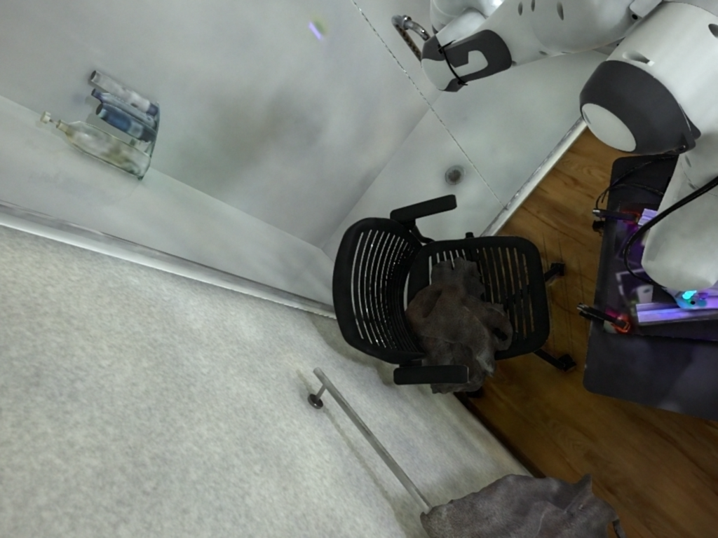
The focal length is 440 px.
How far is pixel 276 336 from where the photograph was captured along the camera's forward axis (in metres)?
1.16

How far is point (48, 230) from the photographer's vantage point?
86.4 cm

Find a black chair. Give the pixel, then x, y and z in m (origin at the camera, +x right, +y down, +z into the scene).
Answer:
(343, 307), at (-0.047, 0.114, 1.302)

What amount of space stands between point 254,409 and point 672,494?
1.47 meters

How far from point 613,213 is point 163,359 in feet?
3.43

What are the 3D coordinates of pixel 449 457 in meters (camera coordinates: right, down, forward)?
(0.260, 0.540, 1.255)

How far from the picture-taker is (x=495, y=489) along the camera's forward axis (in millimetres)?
946

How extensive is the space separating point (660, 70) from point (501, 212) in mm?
1665

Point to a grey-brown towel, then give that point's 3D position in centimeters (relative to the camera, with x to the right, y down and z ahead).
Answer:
[445, 307], at (28.3, 12.5, 143.2)

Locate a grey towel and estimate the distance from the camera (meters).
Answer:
[471,271], 1.516 meters

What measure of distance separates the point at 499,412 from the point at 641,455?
49.8 centimetres

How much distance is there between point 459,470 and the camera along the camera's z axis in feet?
4.01

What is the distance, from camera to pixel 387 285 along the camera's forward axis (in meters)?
1.46

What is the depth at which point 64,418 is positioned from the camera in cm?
55.1

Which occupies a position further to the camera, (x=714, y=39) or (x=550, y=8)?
(x=550, y=8)

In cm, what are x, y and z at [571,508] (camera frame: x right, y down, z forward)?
(50.7, 57.0, 104.2)

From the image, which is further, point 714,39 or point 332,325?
point 332,325

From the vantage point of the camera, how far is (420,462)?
1.10 meters

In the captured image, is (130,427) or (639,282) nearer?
(130,427)

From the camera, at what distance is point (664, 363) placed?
38.11 inches
